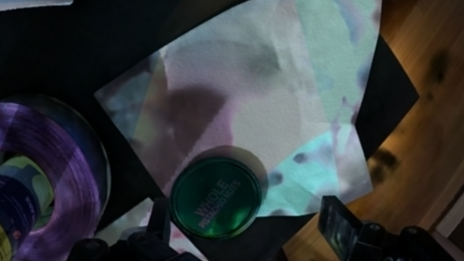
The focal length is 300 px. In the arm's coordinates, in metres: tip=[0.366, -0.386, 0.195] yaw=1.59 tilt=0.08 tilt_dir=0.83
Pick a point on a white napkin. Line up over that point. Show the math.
White napkin: pixel (281, 103)
Spot straight below the gripper: (219, 146)
Gap right in the image ≈ 0.054 m
Gap up in the image ≈ 0.040 m
Image right, in the arm's axes = (cos(yaw), sin(yaw)) = (cos(1.59), sin(1.59)) = (-0.019, 1.000)
Image up, in the arm's axes = (-sin(yaw), cos(yaw)) = (-1.000, -0.019)
Move = gap right · image right + gap up · image up = 0.054 · (-0.019, 1.000) + 0.040 · (-1.000, -0.019) = (-0.041, 0.053) m
Goal = tip + move = (0.366, -0.386) + (-0.041, 0.053) = (0.325, -0.333) m
Length of the move = √((-0.041)² + 0.053²) = 0.067 m
Lined up before the move (within 0.02 m)? 0.067 ≥ 0.02, so no
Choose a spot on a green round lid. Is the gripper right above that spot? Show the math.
Green round lid: pixel (219, 210)
Spot straight below the gripper: (219, 146)
Gap right in the image ≈ 0.001 m
Gap up in the image ≈ -0.063 m
Image right, in the arm's axes = (cos(yaw), sin(yaw)) = (cos(1.59), sin(1.59)) = (-0.019, 1.000)
Image up, in the arm's axes = (-sin(yaw), cos(yaw)) = (-1.000, -0.019)
Move = gap right · image right + gap up · image up = 0.001 · (-0.019, 1.000) + (-0.063) · (-1.000, -0.019) = (0.063, 0.002) m
Goal = tip + move = (0.366, -0.386) + (0.063, 0.002) = (0.429, -0.384) m
Length of the move = √(0.063² + 0.002²) = 0.063 m
Lined up (within 0.02 m)? 0.063 ≥ 0.02, so no
